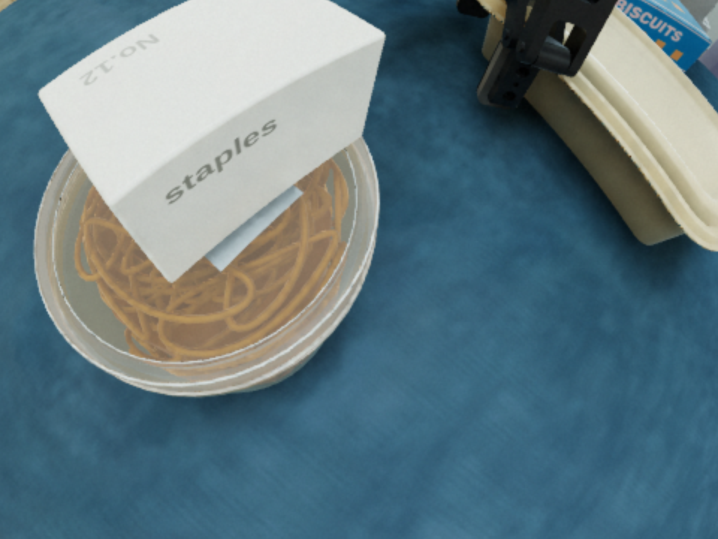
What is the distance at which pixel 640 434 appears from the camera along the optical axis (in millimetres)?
139

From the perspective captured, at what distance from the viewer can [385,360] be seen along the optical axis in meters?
0.14

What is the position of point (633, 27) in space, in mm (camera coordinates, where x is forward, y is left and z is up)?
(183, -174, 162)

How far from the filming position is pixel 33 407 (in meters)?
0.11

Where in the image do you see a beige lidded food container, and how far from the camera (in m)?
(549, 101), 0.185 m

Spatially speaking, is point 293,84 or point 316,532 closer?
point 293,84

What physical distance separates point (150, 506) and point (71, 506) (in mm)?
36

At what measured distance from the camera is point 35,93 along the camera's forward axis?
170 millimetres

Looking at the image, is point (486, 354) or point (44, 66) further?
point (44, 66)

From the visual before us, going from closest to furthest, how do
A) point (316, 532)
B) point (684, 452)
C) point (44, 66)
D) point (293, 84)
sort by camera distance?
point (293, 84), point (316, 532), point (684, 452), point (44, 66)

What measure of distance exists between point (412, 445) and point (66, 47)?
30.4 centimetres

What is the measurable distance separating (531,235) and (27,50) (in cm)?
34.5

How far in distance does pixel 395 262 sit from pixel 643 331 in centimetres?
12.9

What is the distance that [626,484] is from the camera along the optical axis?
13.0cm

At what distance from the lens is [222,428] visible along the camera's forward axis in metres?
0.12

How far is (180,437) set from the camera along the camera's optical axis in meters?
0.12

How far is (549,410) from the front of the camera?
140 mm

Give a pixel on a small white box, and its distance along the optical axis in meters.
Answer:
(243, 135), 0.059 meters

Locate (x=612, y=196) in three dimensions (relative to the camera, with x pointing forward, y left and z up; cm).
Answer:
(17.9, -13.3, 4.1)
